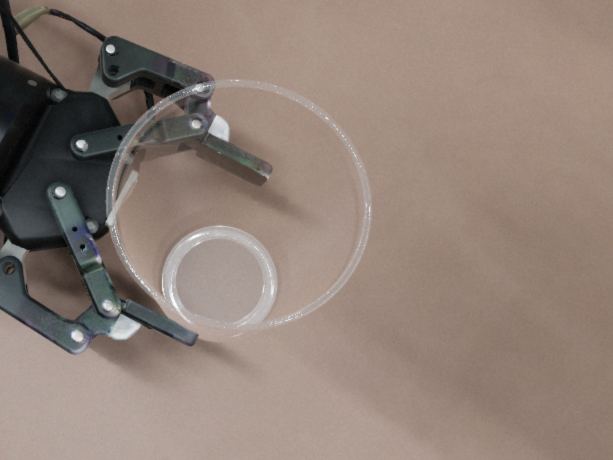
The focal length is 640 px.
How far is point (x=278, y=59) from me, looking through this camera?
=> Somewhere near 40.8 centimetres.
Depth to the clear cup near (x=267, y=231), please.
=> About 35.8 centimetres from the camera.
At what distance from the camera does point (x=134, y=23) appear?
=> About 40.0 centimetres.
How far back from the lens is point (x=401, y=96)?
=> Somewhere near 41.4 centimetres.
So how far away from us is point (x=480, y=168) in this picture?
=> 40.9 centimetres, roughly.
Point (x=441, y=265): more than 20 centimetres from the lens or not? Yes or no?
=> Yes
Tell me the distance from the viewpoint to point (x=546, y=351).
=> I'd say 38.5 centimetres.
Find the depth of point (x=209, y=49).
=> Close to 40.3 centimetres.
